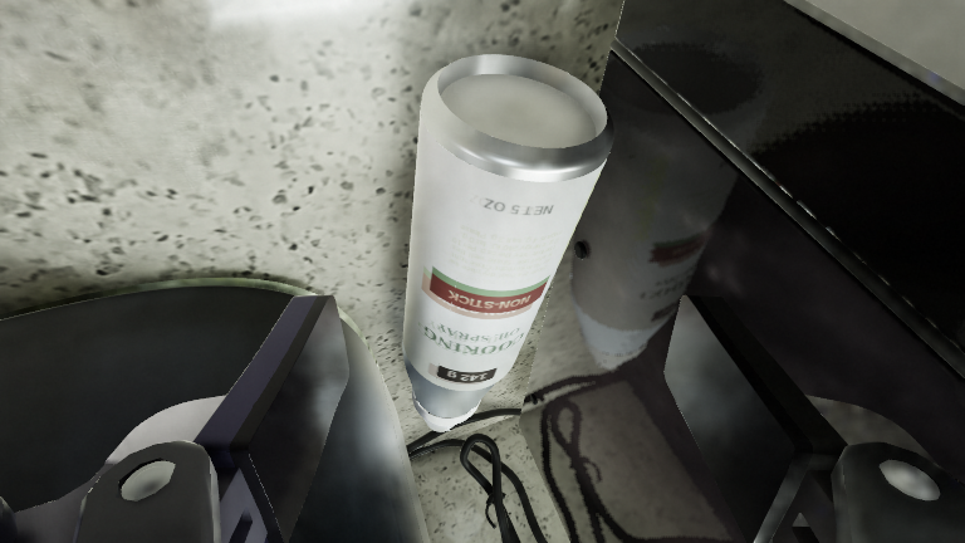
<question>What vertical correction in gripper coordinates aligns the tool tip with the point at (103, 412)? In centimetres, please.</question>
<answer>3.7 down</answer>
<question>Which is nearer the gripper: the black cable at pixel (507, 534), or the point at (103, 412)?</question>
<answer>point at (103, 412)</answer>
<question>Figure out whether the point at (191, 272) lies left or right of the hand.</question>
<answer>left</answer>
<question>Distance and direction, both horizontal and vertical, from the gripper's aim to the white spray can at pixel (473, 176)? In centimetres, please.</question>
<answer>0.7 left / 2.4 up</answer>
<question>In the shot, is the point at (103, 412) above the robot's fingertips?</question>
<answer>no</answer>
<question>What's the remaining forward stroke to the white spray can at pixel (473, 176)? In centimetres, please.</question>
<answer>2.5</answer>
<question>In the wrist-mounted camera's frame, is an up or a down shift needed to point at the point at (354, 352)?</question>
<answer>down</answer>
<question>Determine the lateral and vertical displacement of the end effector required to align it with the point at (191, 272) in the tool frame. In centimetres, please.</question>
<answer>10.6 left / 1.9 down</answer>
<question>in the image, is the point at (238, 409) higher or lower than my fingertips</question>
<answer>lower</answer>
